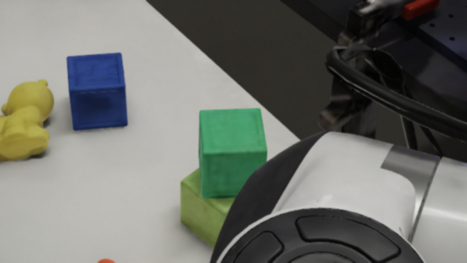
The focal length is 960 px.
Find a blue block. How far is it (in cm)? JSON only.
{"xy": [100, 77], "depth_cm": 93.7}
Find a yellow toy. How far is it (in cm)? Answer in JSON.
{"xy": [24, 119], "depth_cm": 92.3}
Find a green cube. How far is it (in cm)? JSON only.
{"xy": [241, 155], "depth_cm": 79.2}
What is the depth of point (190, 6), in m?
2.156
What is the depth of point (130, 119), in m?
0.974
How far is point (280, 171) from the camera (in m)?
0.375
